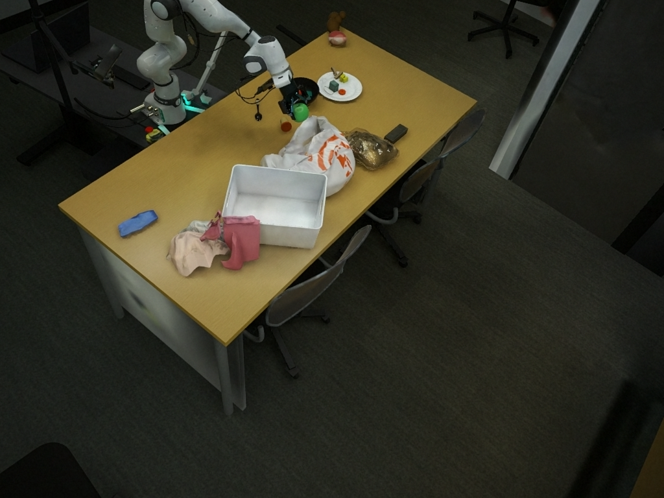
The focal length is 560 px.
Give me the range from the camera to the chair @ (390, 204). In feet, please. I'd estimate 9.3 feet.
please estimate depth for the white plastic bin @ (295, 203)
In feet, please. I'd estimate 7.6 feet.
What distance is the white plate @ (349, 85) from the camera at (feet)? Roughly 9.2 feet.
Estimate the true distance between the white plastic bin @ (295, 203) and the light pink cloth @ (179, 251). In feet, please. They're about 1.7 feet apart.
How much distance separates the camera from the surface at (338, 46) (feet)? Approximately 9.9 feet.
Depth check: which is nearer the camera, the light pink cloth @ (179, 251) or the surface at (415, 173)? The light pink cloth @ (179, 251) is closest.
